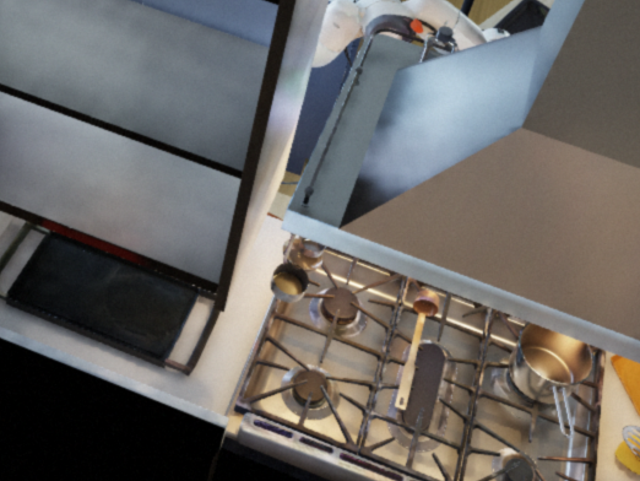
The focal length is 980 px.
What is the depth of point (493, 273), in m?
1.427
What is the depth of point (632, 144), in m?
1.197
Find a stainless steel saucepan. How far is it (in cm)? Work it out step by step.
Position in the image: (537, 354)
Edge pixels: (508, 365), (574, 389)
Apparent size = √((574 − 508)² + (389 − 365)²) = 70 px
Actual size ≈ 14.9 cm
Distance = focal length × actual size / apparent size = 980 × 14.9 / 70 = 208.6 cm
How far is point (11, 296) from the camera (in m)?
2.229
